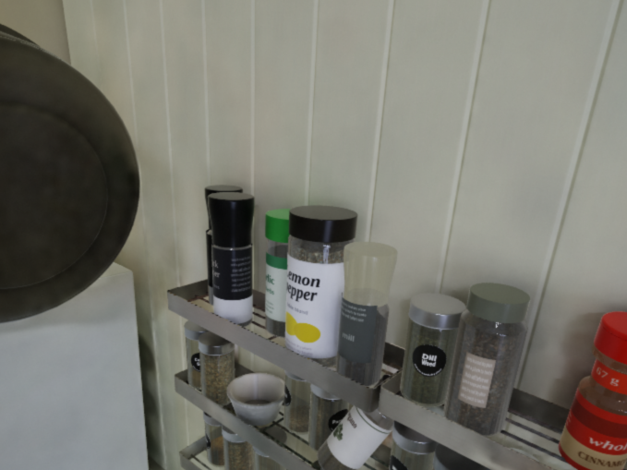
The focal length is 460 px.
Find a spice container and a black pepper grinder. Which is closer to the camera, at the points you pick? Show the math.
Spice container: at (367, 349), depth: about 41.0 cm
Black pepper grinder: at (236, 257), depth: about 49.1 cm
Comparison: 41.0 < 49.1
Closer: spice container
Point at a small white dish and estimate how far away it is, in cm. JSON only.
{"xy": [244, 392], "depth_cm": 60.0}
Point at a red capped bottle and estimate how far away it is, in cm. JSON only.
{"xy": [598, 433], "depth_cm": 32.1}
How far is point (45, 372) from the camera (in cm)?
62.6
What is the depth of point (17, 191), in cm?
35.9
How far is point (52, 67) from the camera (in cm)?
34.6
